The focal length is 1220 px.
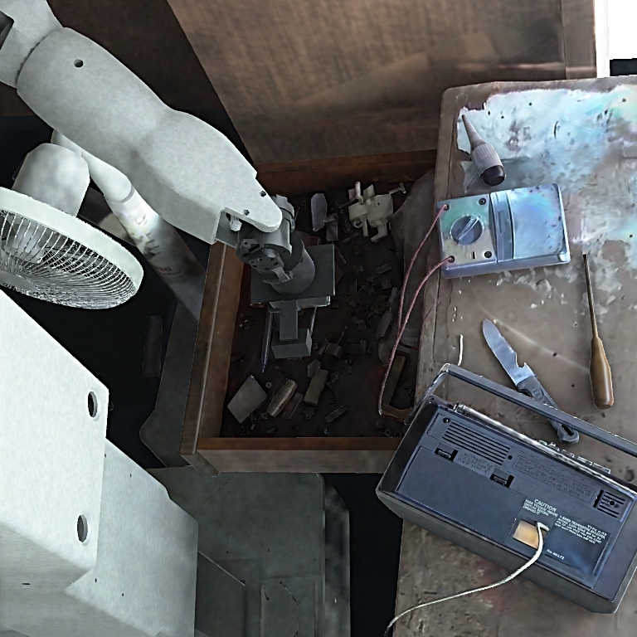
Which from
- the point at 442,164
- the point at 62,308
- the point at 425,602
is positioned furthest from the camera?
the point at 62,308

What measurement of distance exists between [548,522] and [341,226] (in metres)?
0.59

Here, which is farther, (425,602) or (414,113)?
(414,113)

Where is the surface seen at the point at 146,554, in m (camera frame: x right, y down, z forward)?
(-0.201, 0.275, 1.422)

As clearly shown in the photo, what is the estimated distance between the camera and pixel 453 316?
1422mm

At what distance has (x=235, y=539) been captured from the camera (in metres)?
1.89

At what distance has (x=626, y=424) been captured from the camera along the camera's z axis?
1325 millimetres

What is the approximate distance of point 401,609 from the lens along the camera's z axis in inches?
51.16

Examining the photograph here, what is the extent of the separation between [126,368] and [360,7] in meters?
1.06

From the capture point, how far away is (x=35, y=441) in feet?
3.38

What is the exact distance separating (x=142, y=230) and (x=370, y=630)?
2.581 ft

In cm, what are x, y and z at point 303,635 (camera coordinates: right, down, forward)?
(-2.3, 47.0, 180.7)

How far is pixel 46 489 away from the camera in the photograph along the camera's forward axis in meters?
1.04

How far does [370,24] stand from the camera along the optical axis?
152.7cm

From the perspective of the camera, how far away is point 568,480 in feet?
4.03

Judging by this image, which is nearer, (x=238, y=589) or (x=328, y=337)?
(x=328, y=337)

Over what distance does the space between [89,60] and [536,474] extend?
0.65m
